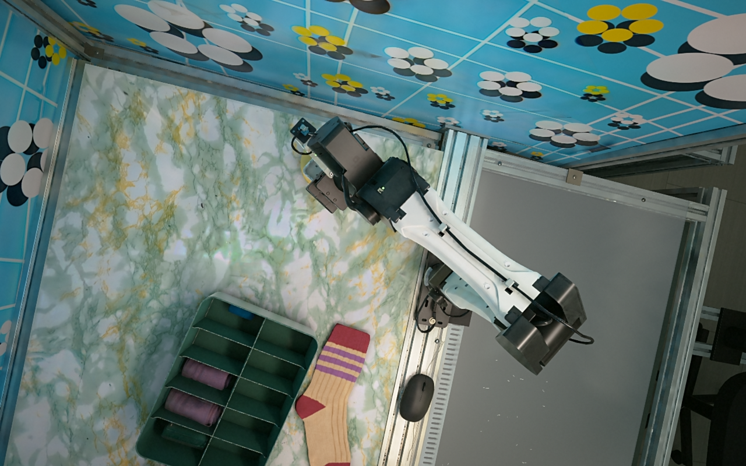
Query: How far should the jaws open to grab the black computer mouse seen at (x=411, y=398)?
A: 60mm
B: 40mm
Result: A: 60mm
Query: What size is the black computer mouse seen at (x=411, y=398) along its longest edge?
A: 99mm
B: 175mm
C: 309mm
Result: A: 99mm
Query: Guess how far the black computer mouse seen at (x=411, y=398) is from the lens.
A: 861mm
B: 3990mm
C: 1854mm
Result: A: 861mm
